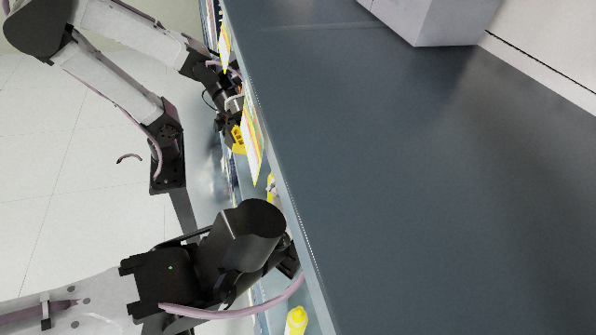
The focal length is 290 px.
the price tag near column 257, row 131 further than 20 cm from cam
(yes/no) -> yes
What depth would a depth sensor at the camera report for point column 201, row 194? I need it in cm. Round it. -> 177 cm
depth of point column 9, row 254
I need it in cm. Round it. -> 141 cm
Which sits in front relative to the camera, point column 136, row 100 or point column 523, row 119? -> point column 523, row 119
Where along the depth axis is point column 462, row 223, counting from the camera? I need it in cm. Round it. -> 21 cm
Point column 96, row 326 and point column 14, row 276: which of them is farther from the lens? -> point column 14, row 276
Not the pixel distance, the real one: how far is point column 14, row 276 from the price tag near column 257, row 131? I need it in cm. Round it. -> 174 cm
